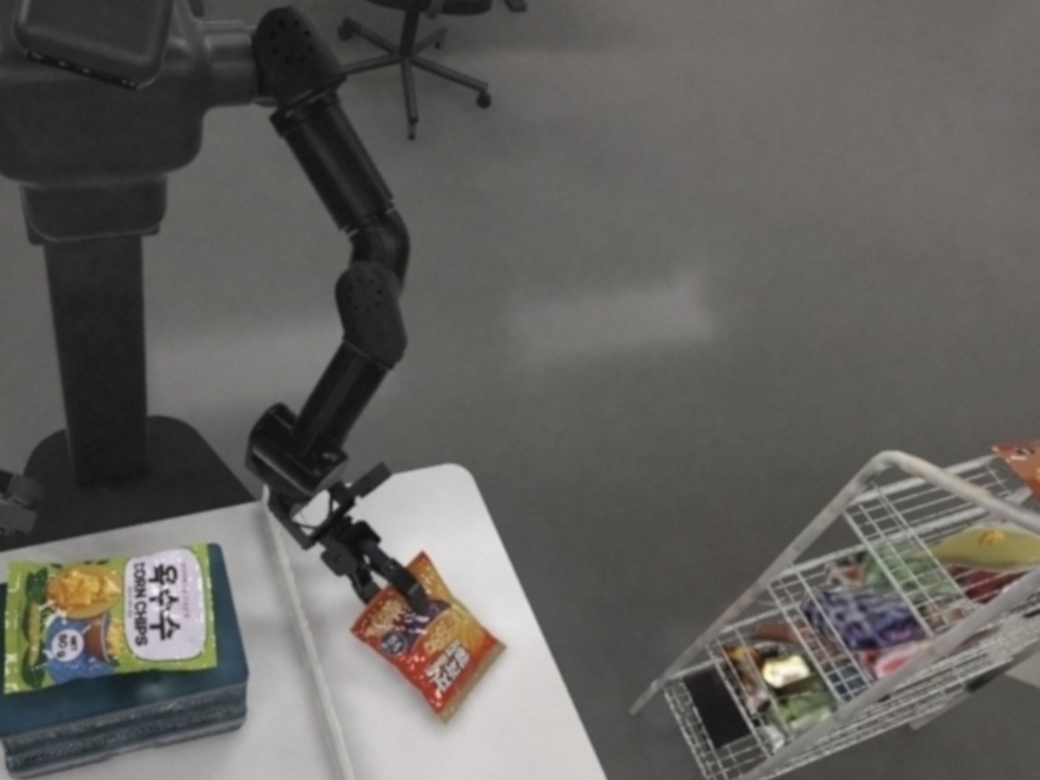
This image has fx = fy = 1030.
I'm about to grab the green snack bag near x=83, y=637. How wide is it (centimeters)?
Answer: Approximately 15 cm.
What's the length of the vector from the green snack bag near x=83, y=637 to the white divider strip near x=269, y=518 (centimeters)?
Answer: Roughly 43 cm.
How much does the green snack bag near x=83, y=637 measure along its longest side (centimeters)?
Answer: close to 24 cm
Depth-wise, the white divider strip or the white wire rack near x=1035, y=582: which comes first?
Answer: Should be the white wire rack.
